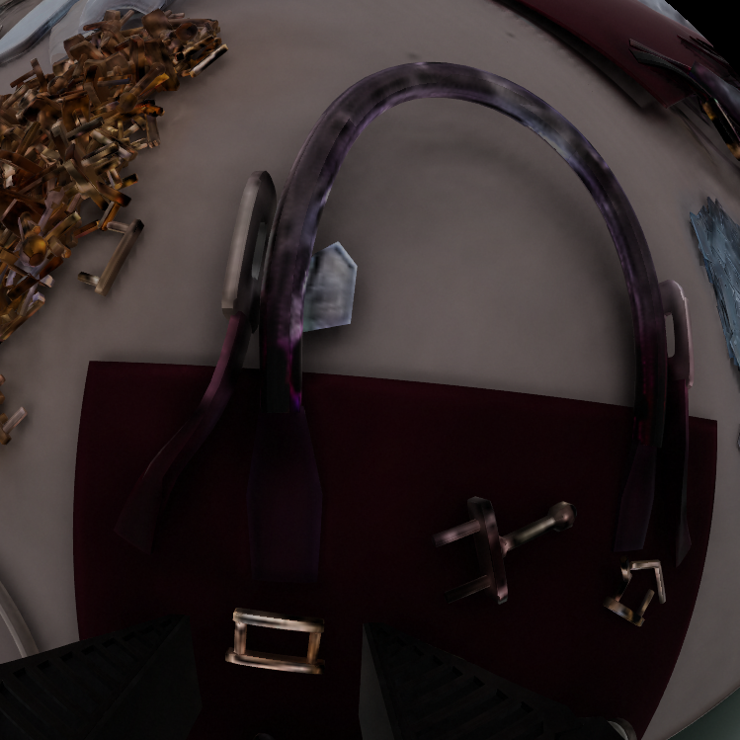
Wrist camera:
What vertical offset, in the gripper frame, lies between pixel (605, 133) and the gripper's approach axis?
a. 7.3 in down
b. 7.3 in up
b.
gripper pushed 1.5 in where it points... still short of pixel (388, 58)?
a. Yes
b. No
b.
How far from the tips of my gripper is pixel (578, 123)?
a. 8.8 in
b. 17.4 in
a.
What's the left-right and up-down distance between where the gripper is pointing and pixel (388, 58)?
a. 1.5 in to the right; 8.0 in down
b. 1.5 in to the left; 8.0 in down
c. 1.5 in to the right; 8.0 in up
d. 1.5 in to the left; 8.0 in up
c.
Tell me the sideways offset of pixel (605, 133) relative to the end effector.
a. 5.5 in to the right
b. 5.5 in to the left
a.
Camera distance of pixel (605, 133)?
a. 9.7 in
b. 15.4 in
c. 3.9 in
d. 6.1 in
c.
